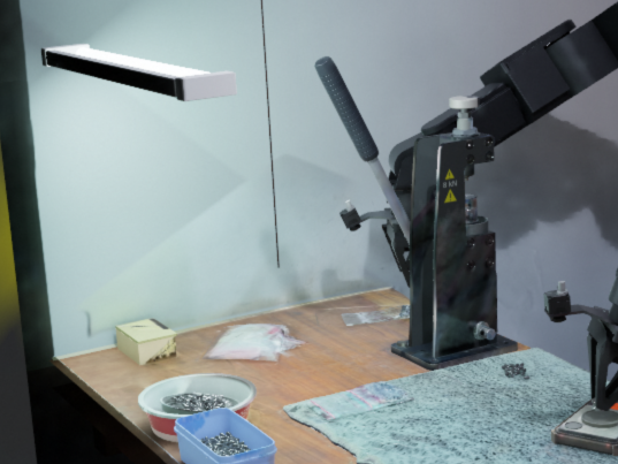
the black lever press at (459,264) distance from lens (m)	1.82
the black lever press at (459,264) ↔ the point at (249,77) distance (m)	0.45
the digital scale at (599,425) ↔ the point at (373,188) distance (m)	0.74
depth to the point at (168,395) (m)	1.68
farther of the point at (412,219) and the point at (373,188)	point at (373,188)
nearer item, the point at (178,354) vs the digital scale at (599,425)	digital scale at (599,425)
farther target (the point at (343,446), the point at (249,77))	point at (249,77)
